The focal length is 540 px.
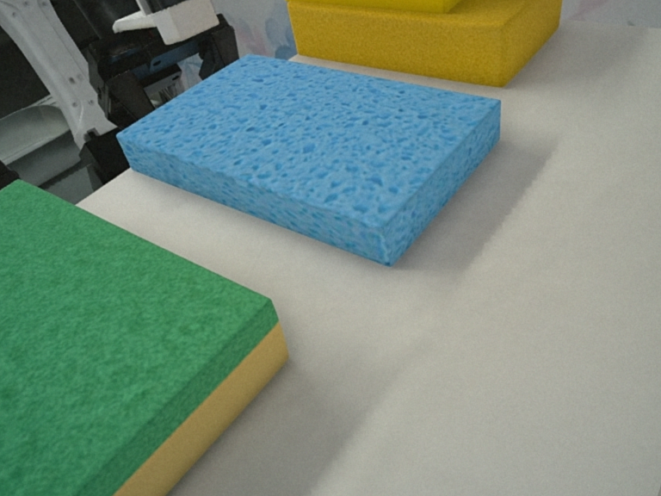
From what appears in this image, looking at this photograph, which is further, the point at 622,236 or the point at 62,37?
the point at 62,37

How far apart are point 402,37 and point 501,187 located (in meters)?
0.10

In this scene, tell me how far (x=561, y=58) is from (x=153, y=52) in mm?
292

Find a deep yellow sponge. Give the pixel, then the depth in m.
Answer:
(507, 30), 0.209 m

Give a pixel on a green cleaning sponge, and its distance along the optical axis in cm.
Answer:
(58, 339), 12.4 cm

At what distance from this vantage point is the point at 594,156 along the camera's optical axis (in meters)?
0.18

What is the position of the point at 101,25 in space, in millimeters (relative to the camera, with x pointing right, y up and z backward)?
(-172, 167, -417)

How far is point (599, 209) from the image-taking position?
0.531ft

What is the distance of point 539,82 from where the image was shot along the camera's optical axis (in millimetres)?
224

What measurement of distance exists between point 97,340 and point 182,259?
0.093 ft

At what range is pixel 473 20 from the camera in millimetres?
215

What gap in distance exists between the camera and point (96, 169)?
64.8 cm

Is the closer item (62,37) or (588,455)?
(588,455)

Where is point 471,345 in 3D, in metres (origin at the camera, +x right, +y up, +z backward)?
(0.034, -0.024, -0.132)

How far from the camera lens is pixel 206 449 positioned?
0.393ft

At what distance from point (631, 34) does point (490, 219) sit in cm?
14.4

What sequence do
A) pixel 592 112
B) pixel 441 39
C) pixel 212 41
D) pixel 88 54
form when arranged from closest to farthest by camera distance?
pixel 592 112
pixel 441 39
pixel 88 54
pixel 212 41

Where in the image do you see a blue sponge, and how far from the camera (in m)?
[362,151], 0.174 m

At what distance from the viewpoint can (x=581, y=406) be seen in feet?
0.38

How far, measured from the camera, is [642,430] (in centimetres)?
11.0
